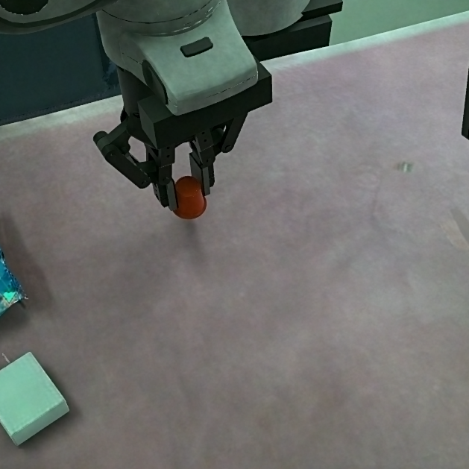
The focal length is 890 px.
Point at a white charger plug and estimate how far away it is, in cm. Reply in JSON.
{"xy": [13, 392], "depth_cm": 68.2}
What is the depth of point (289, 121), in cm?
86.2
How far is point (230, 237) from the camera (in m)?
0.789
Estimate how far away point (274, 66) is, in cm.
90.1
